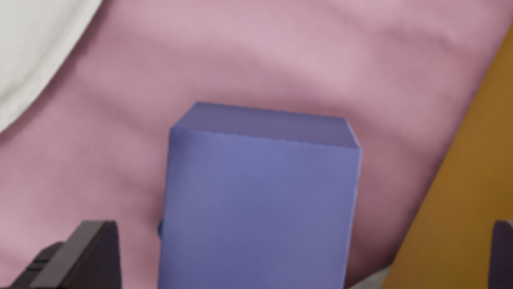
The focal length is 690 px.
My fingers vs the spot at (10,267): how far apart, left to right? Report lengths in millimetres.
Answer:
Left: 138 millimetres
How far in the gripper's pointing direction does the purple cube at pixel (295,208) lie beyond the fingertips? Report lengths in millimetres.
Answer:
75 millimetres
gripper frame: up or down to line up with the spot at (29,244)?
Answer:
Down
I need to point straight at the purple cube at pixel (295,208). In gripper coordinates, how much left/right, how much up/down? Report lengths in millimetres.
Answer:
Left: 1 millimetre, down: 16 millimetres
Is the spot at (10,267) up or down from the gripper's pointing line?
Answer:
Down
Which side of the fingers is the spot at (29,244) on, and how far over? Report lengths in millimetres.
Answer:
Left: 127 millimetres
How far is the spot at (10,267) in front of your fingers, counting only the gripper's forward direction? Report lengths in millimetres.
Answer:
154 millimetres
